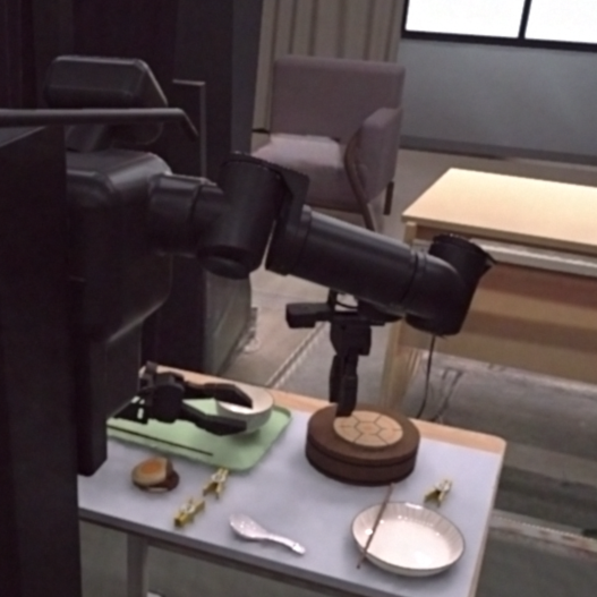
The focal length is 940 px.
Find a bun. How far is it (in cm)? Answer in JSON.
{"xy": [159, 467], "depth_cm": 168.2}
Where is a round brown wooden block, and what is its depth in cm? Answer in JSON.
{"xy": [393, 465], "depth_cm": 168.4}
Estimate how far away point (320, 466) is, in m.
1.729
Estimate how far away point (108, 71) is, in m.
1.212
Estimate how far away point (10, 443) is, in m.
1.093
